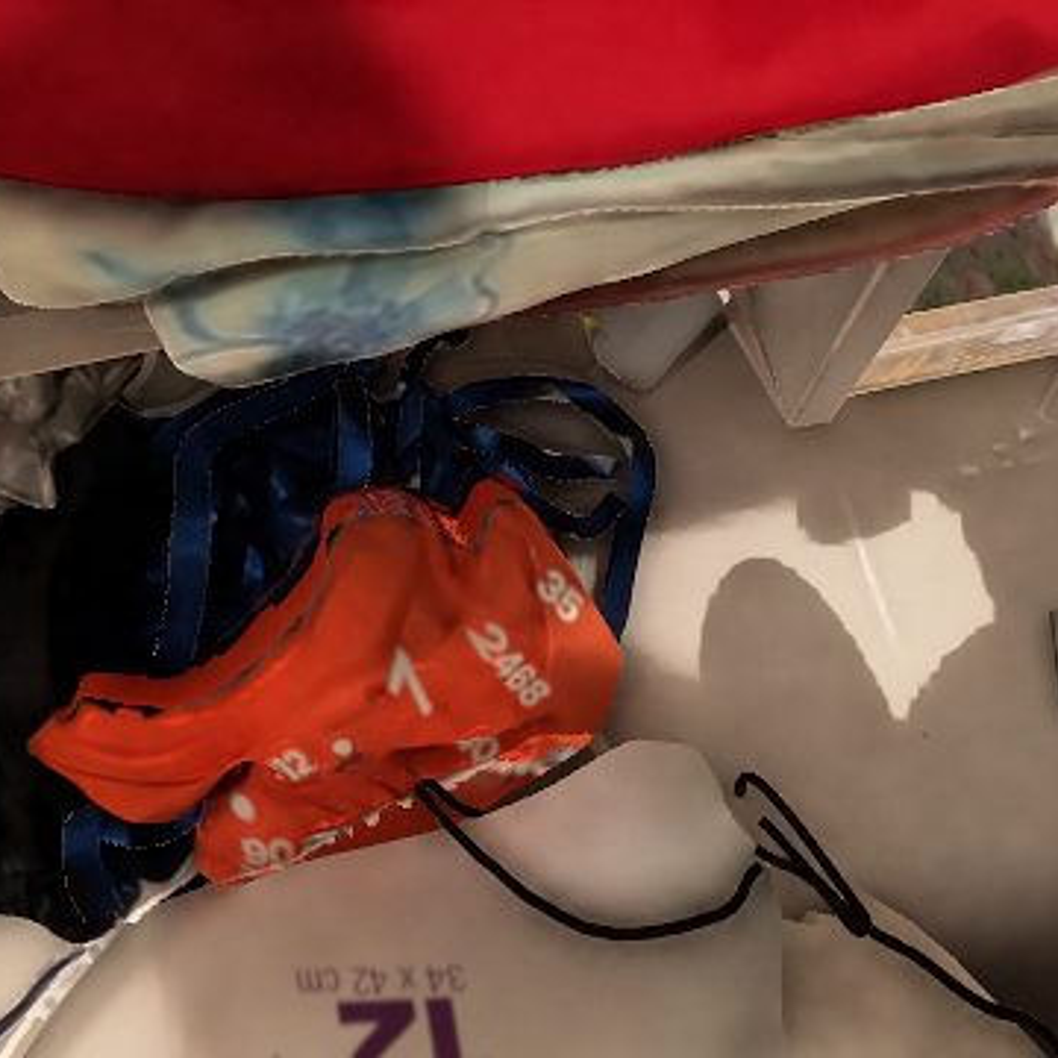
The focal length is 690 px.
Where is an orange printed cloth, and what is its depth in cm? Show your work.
Pixel: (274, 768)
Endpoints: (184, 816), (560, 552)
Size in the image = √((560 - 184)² + (816 - 552)²) = 459 px
Actual size ≈ 13.4 cm
Depth = focal length · actual size / size in the image = 690 · 13.4 / 459 = 20.1 cm
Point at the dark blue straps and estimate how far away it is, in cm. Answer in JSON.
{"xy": [236, 542], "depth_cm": 23.6}
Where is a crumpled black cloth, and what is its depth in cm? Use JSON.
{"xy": [48, 589], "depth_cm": 21.8}
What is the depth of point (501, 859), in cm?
17.6
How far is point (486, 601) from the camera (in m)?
0.197
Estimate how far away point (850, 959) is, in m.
0.180
